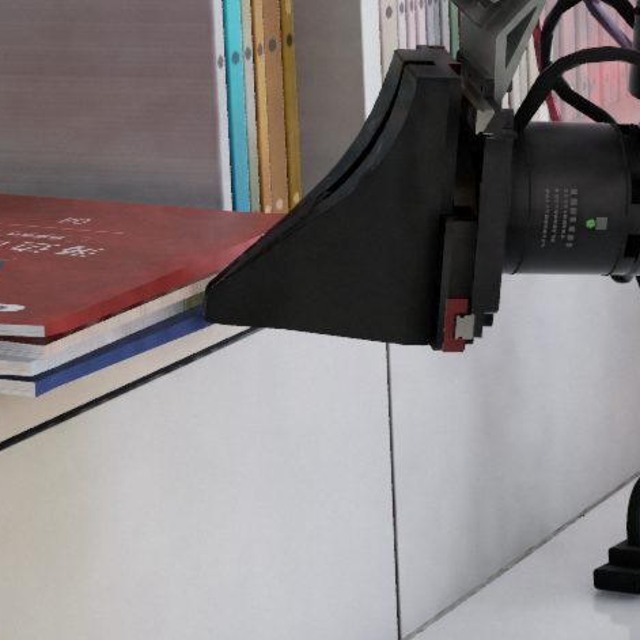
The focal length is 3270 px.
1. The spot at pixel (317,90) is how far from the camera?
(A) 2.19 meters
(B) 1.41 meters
B
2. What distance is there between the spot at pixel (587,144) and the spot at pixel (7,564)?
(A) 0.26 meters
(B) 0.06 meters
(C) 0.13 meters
A
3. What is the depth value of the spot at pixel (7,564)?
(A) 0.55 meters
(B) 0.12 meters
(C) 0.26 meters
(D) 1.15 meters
D
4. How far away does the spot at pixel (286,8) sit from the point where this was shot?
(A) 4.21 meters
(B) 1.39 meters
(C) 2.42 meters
B
